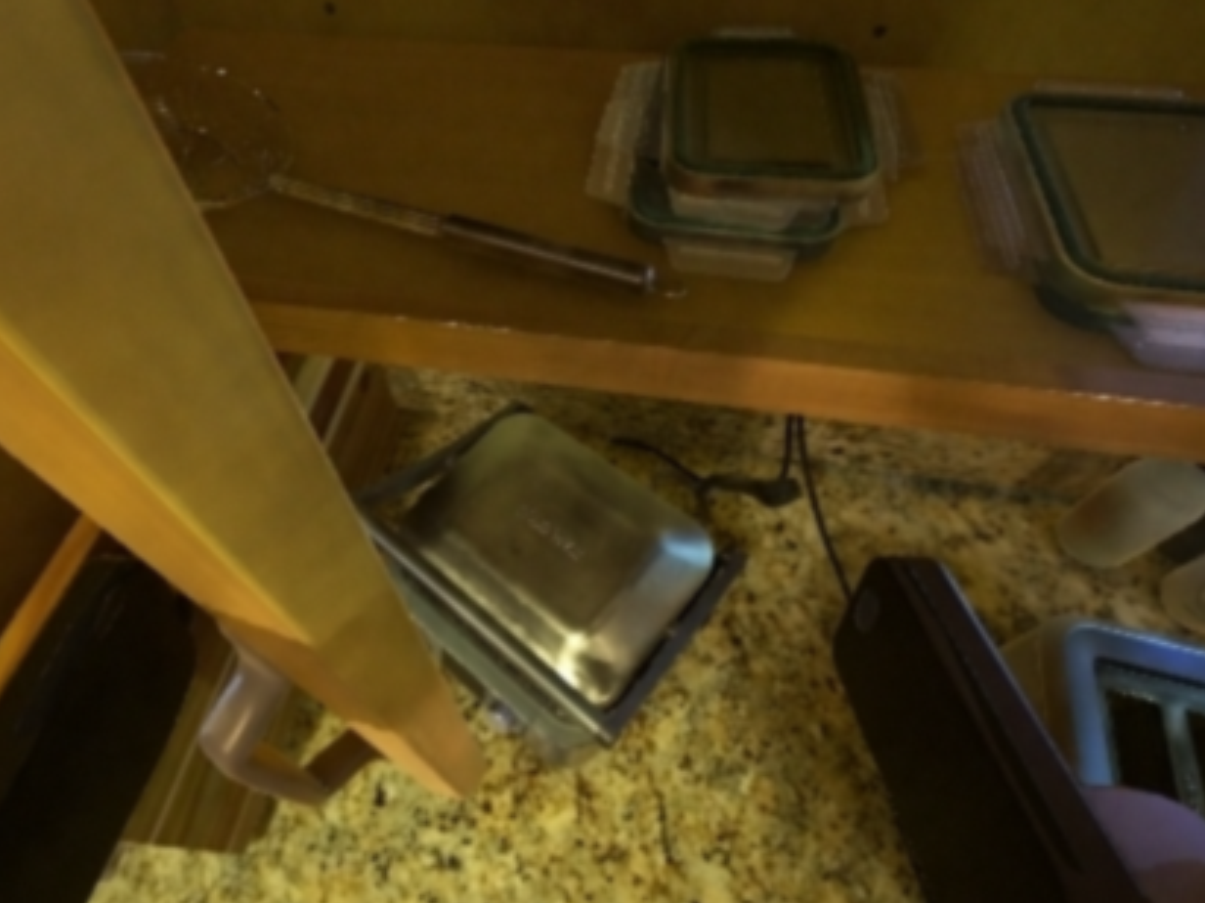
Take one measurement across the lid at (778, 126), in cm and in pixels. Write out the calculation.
Real size ≈ 16.3 cm
Edge pixels: (622, 117), (917, 134)
Apparent size = √((917 - 622)² + (134 - 117)²) = 295 px
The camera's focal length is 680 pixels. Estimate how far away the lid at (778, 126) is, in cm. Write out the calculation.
Depth = focal length × real size / apparent size = 680 × 16.3 / 295 = 37.6 cm
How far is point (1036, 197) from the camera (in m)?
0.358
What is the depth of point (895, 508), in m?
0.841
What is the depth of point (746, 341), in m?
0.345
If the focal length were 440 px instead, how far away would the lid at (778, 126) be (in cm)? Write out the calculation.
Depth = focal length × real size / apparent size = 440 × 16.3 / 295 = 24.3 cm
